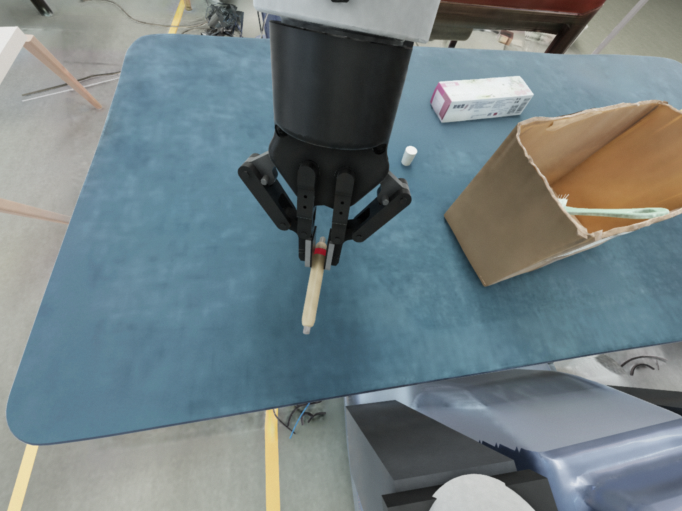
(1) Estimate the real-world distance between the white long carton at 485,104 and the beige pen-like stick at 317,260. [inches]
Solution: 19.1 in
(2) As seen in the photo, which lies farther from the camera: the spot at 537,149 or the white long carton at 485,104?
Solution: The white long carton at 485,104
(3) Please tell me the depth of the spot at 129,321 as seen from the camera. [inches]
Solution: 11.2 in
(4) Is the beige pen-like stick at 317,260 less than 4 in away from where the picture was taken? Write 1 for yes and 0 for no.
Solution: 0
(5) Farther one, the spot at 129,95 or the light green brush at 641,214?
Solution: The spot at 129,95
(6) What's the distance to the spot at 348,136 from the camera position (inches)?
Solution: 5.0 in
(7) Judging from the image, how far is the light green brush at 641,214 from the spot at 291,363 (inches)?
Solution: 16.0 in
